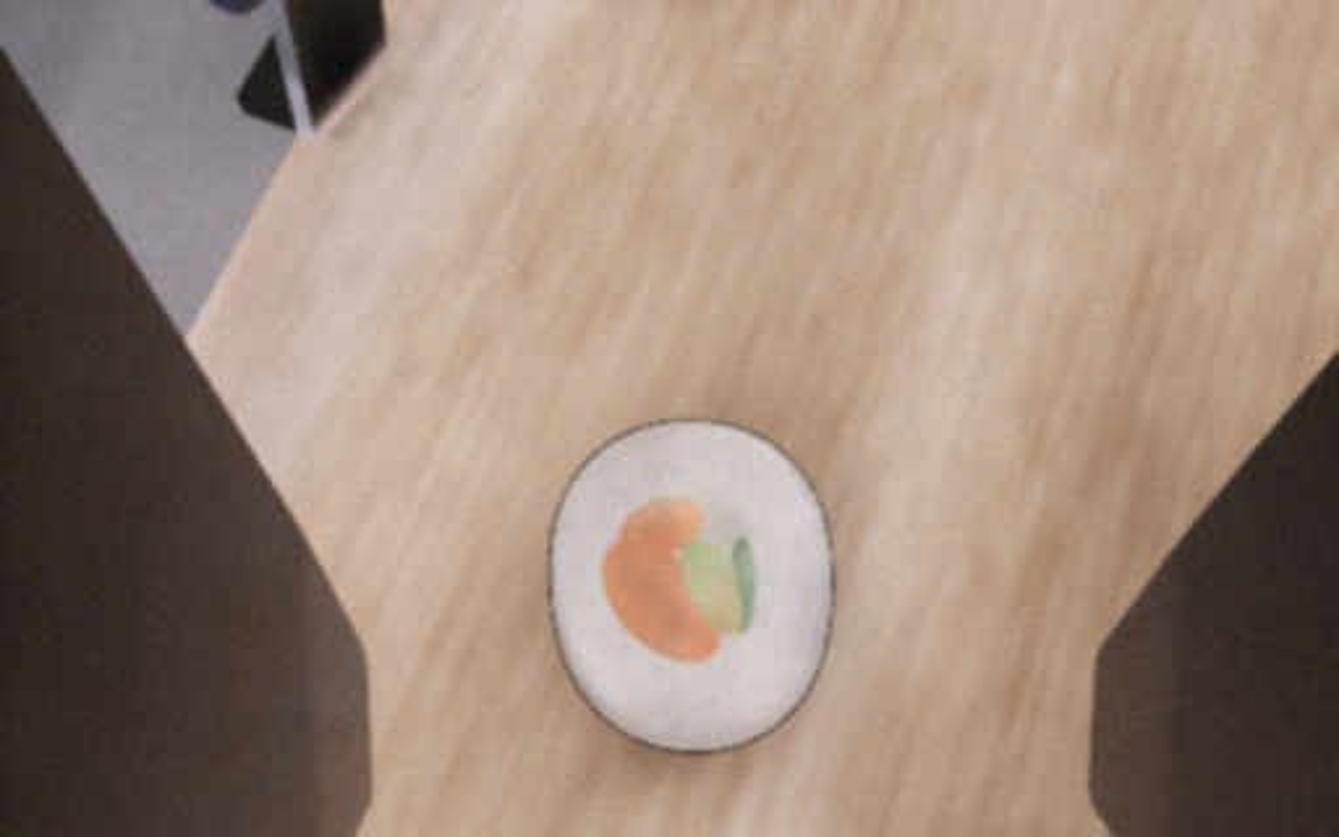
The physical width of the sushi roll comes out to 3.2 centimetres.
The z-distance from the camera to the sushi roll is 13.8 centimetres.
